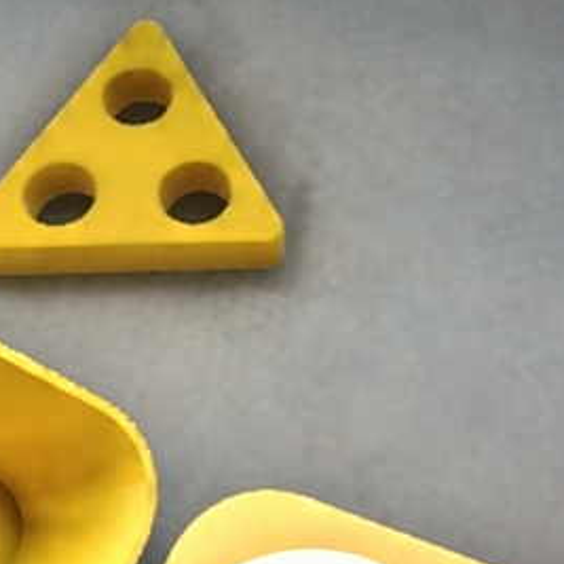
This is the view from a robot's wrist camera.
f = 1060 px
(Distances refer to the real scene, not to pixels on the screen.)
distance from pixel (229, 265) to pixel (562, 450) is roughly 61 mm
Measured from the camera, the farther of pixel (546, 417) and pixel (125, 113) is pixel (125, 113).
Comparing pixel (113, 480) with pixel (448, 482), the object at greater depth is pixel (448, 482).
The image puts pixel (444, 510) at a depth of 160 mm.
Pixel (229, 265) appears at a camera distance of 176 mm.
